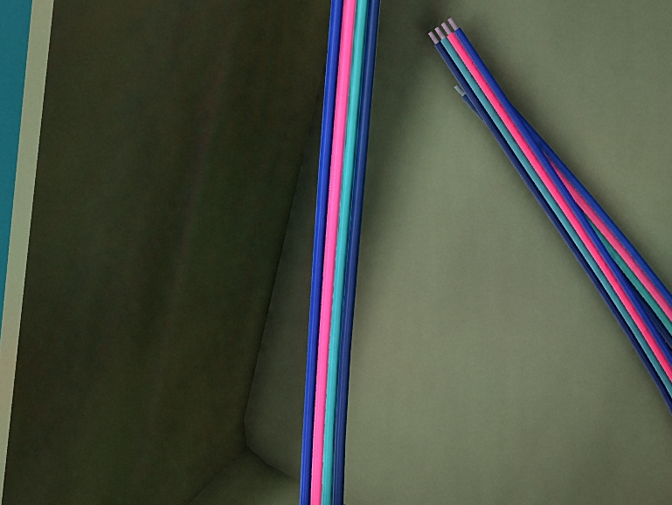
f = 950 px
<question>Check whether the distance from the camera to the point at (180,428) is below 8 centimetres. Yes or no?</question>
<answer>no</answer>
<question>Check if the point at (466,317) is closer to camera than the point at (347,318). Yes or no?</question>
<answer>no</answer>
<question>Compute the depth of the point at (321,284) in camera coordinates.</question>
<answer>10.4 centimetres</answer>
<question>For this image, determine the depth of the point at (199,490).</question>
<answer>17.7 centimetres</answer>
<question>I need to know if the point at (599,374) is closer than 9.7 centimetres to the camera. Yes or no?</question>
<answer>no</answer>
<question>the depth at the point at (223,247)?</question>
<answer>14.9 centimetres</answer>
<question>how far is it the point at (180,428) to the point at (223,247)</question>
<answer>3.4 centimetres</answer>
<question>How far is the point at (199,490) to the point at (321,284)?</question>
<answer>8.7 centimetres</answer>
